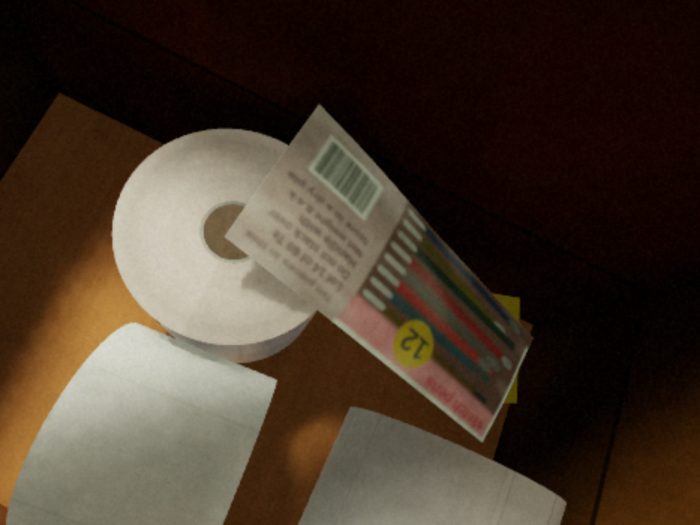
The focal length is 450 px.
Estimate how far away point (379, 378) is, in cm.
27.2
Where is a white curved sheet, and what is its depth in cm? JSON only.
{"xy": [102, 500], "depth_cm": 14.9}
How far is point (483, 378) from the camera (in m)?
0.235
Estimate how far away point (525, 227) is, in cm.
20.4
